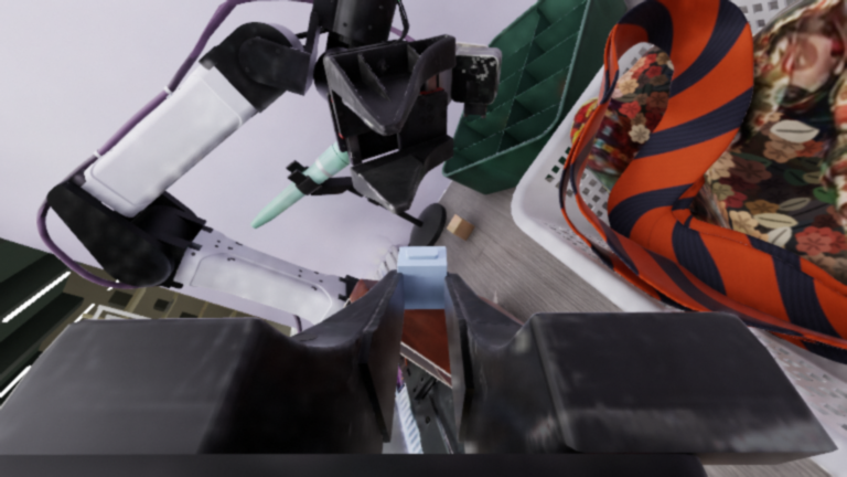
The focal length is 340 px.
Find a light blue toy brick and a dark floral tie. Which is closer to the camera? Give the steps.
Light blue toy brick: at (431, 265), depth ≈ 13.6 cm
Dark floral tie: at (791, 161), depth ≈ 20.8 cm
Comparison: 13.6 < 20.8
Answer: light blue toy brick
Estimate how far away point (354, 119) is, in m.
0.263
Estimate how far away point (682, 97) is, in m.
0.232
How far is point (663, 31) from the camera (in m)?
0.248
